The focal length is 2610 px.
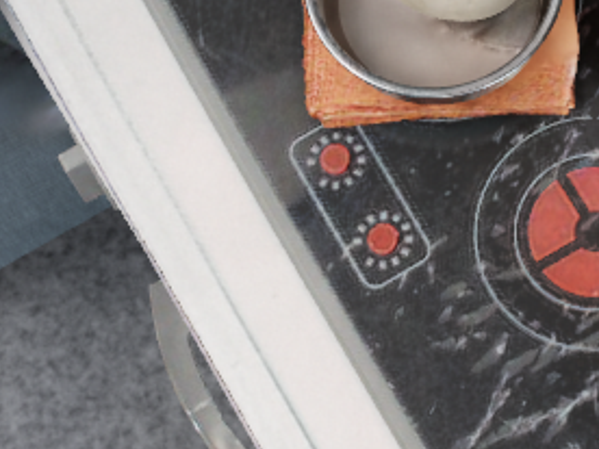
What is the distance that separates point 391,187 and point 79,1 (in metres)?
0.15

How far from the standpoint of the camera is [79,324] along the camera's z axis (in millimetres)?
1664

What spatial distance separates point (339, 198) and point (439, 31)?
0.248 ft

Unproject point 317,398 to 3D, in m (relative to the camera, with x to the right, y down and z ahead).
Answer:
(0.007, 0.065, 0.978)

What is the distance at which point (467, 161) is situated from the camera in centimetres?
99.2

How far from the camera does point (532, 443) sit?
960 millimetres

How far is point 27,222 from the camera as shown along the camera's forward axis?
1.63 m

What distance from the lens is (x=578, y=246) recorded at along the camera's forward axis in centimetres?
97.8

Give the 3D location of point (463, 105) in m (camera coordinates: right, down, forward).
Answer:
(0.063, -0.046, 0.993)

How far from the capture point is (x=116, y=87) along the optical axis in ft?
3.35

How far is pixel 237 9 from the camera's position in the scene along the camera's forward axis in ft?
3.34

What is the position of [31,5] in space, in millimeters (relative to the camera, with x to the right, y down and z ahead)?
(-106, -87, 1034)

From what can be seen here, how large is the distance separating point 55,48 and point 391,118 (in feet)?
0.45

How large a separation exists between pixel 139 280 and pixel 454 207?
0.70 meters

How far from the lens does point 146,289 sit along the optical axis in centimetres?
166.5

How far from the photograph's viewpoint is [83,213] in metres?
1.66
